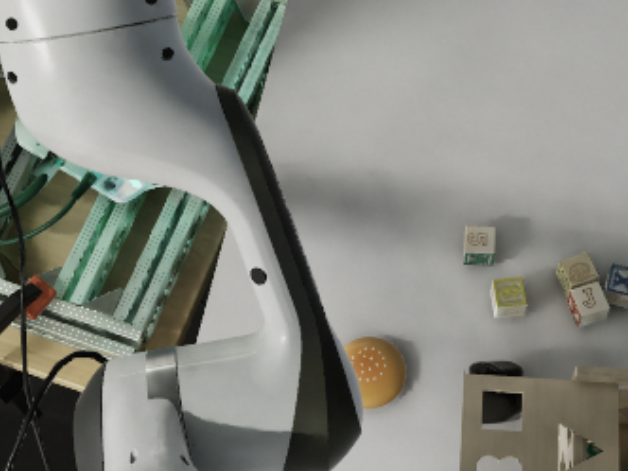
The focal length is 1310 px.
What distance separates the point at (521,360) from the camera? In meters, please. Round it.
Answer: I'd say 1.3 metres.
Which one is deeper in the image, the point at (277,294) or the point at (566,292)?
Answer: The point at (566,292) sits farther back.
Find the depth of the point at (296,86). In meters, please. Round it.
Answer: The camera is 1.4 metres from the point at (296,86).
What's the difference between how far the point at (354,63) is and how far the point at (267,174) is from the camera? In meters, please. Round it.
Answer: Roughly 0.6 metres.
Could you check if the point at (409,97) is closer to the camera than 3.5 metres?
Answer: Yes
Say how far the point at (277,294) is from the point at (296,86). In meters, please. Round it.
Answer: approx 0.6 metres
